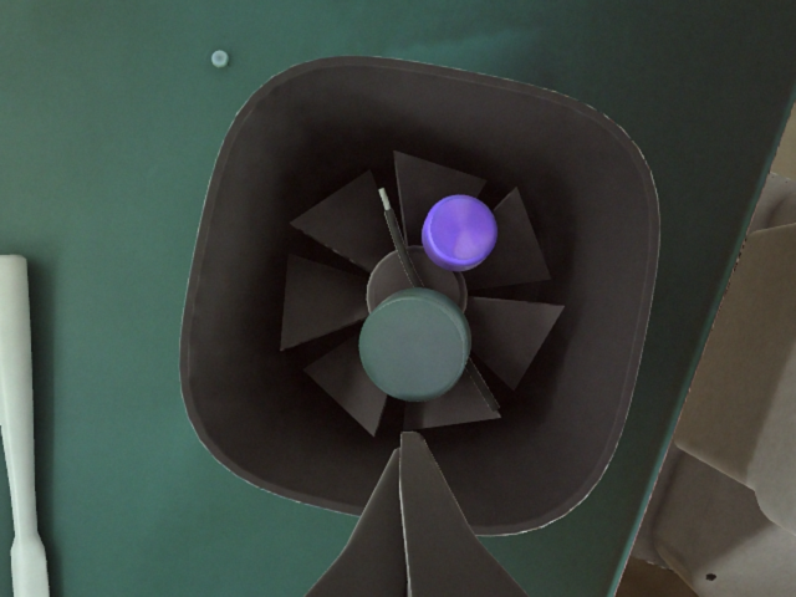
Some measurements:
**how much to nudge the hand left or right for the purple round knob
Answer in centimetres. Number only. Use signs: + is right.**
+2.1

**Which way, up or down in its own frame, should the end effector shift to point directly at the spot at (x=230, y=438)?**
down

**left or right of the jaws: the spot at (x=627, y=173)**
right

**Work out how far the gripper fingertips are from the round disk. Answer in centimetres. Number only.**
12.0

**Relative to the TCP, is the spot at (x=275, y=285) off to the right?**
No.

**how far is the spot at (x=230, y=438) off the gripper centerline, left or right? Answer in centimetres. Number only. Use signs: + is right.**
-6.0

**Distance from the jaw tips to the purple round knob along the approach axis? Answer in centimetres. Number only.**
13.7

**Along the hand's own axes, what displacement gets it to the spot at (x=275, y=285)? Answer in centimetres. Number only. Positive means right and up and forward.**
(-5.7, -5.8, +16.8)

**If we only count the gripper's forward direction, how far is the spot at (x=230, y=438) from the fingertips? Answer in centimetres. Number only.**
8.8

